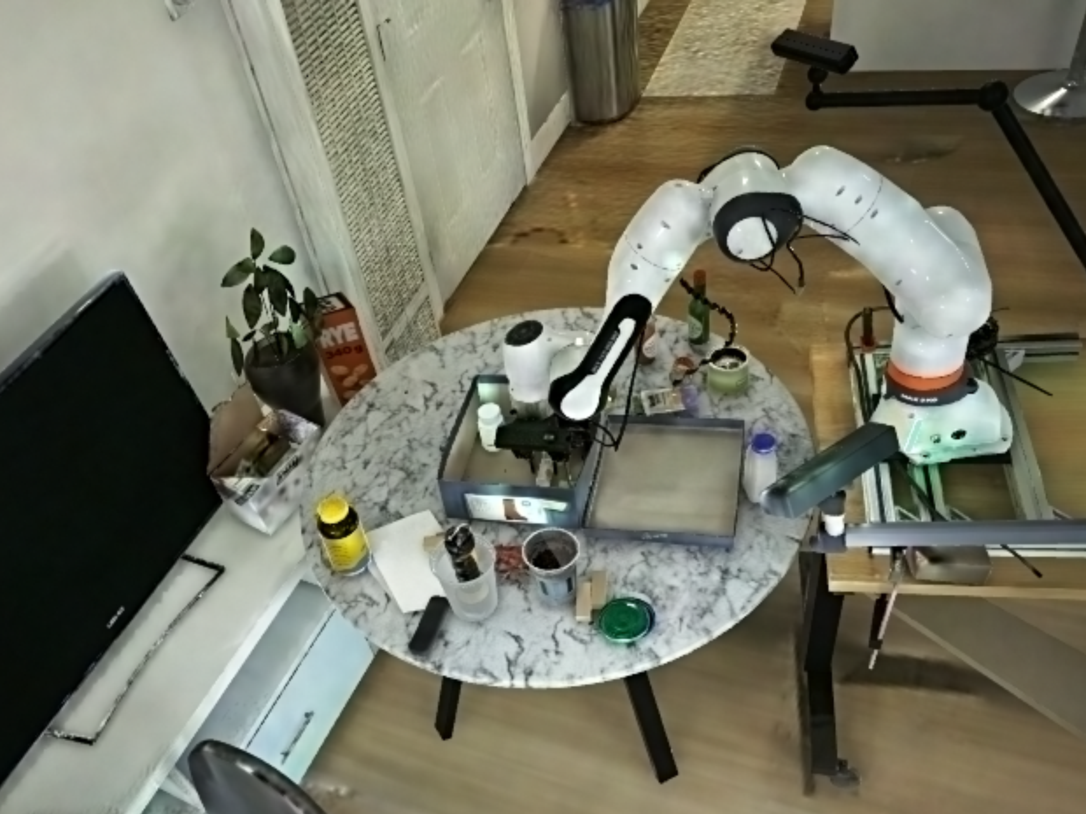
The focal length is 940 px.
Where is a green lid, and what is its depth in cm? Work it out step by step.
Location: (612, 618)
Endpoints: (597, 620), (649, 620)
Apparent size = 649 − 597 = 52 px
True size ≈ 8.9 cm
Depth = focal length × true size / apparent size = 940 × 8.9 / 52 = 160.9 cm
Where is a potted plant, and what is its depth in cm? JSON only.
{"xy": [286, 366], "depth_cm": 216.7}
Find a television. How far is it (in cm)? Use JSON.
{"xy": [23, 529], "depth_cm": 175.0}
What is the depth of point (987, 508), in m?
1.590
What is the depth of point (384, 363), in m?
3.041
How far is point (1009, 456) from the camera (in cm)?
158.9
